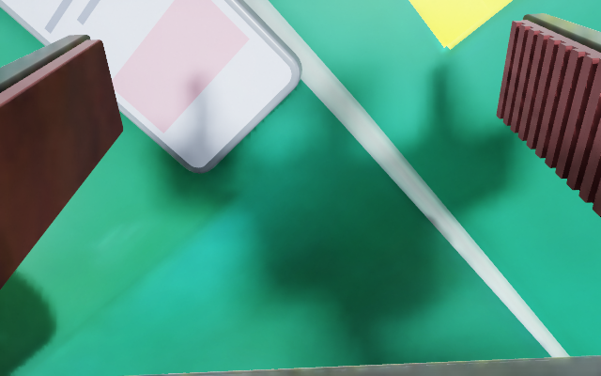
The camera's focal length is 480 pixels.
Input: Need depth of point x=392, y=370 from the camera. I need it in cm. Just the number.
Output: 2.4
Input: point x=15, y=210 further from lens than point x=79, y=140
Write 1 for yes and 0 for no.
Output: 0
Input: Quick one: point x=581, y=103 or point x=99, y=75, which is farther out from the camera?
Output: point x=99, y=75
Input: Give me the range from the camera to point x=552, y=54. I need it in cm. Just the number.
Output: 8.6
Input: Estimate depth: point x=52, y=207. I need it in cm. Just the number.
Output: 7.9
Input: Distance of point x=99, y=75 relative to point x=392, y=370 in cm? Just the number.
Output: 9.5
